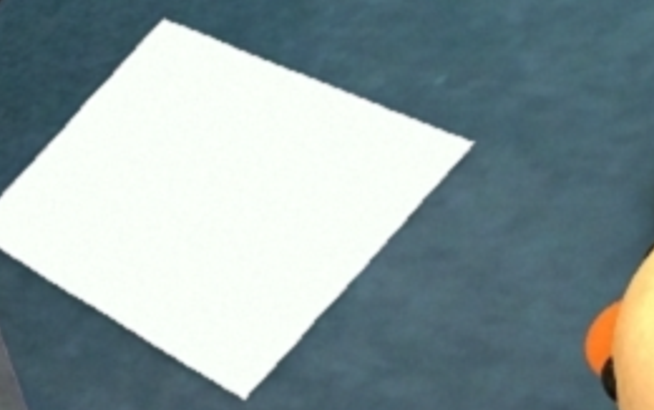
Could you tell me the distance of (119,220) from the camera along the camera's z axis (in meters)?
0.903

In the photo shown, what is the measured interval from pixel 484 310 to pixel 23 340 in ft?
0.720

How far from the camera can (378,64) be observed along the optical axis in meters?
0.904

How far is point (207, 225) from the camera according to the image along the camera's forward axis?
2.879 feet

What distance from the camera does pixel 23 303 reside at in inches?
35.25

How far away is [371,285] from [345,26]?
0.162 meters

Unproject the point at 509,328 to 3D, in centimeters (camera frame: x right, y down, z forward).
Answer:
(7.1, 4.8, 77.5)

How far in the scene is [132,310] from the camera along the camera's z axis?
86.1 cm

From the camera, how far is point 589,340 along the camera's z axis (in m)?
0.557

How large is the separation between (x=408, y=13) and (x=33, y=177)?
0.197 metres

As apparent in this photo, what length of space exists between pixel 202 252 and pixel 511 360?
0.167 metres

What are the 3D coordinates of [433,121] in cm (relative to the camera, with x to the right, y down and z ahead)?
(4.6, -3.6, 86.5)

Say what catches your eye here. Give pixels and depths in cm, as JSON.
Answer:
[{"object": "white rectangular sheet", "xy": [194, 240], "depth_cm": 87.5}]

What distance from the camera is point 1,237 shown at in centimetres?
92.8

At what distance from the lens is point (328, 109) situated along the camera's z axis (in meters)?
0.895
